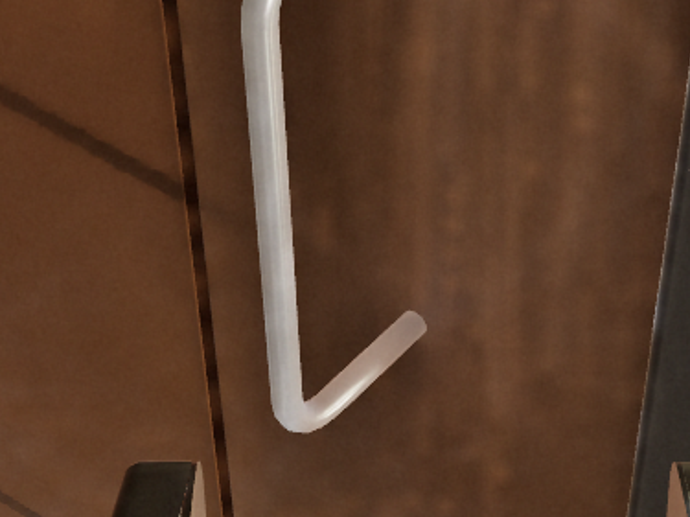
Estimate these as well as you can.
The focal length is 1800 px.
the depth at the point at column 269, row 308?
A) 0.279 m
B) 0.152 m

A

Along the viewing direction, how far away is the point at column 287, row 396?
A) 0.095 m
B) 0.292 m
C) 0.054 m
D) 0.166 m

B

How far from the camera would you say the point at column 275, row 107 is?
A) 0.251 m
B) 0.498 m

A

